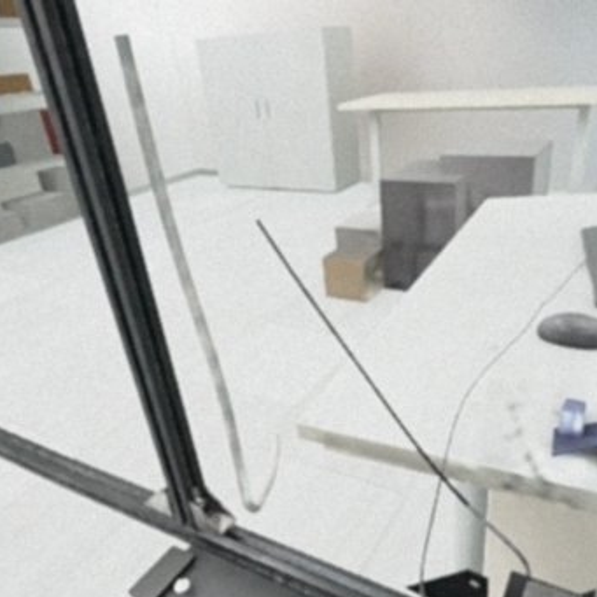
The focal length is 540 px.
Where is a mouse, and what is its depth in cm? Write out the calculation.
Position in the image: (557, 328)
Opposite edges: (576, 311), (576, 349)
Size in the image = 349 - 311 = 38 px
Real size ≈ 5.0 cm
Distance from the camera = focal length · real size / size in the image = 540 · 5.0 / 38 = 71.1 cm
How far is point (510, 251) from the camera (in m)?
1.043
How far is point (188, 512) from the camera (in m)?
0.401
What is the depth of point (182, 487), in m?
0.389
